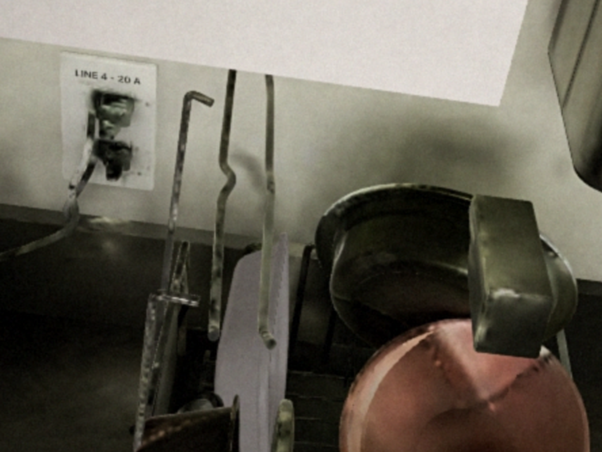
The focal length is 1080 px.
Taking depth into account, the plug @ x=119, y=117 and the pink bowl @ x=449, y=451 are 33.5 centimetres apart.
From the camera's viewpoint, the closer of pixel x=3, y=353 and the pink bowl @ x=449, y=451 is the pink bowl @ x=449, y=451.
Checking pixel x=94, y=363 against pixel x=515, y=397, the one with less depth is pixel x=515, y=397.
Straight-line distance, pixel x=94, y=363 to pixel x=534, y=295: 52.7 centimetres.
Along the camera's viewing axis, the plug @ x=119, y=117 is 79.7 centimetres out.
